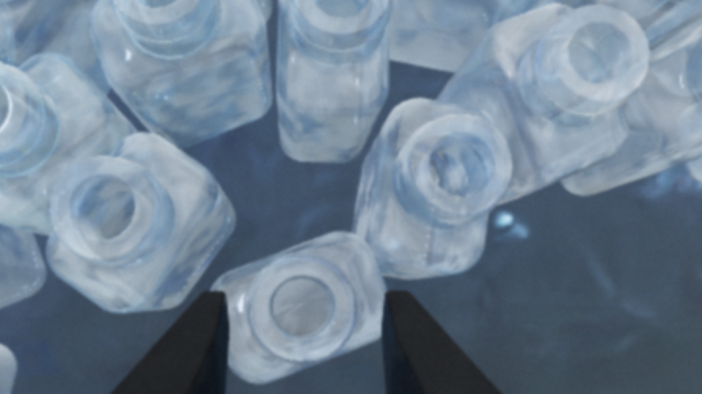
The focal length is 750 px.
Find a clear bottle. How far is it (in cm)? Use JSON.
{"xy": [112, 215], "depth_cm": 18.0}
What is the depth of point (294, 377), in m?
0.20
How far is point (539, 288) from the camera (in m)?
0.21
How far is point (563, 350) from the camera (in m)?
0.21
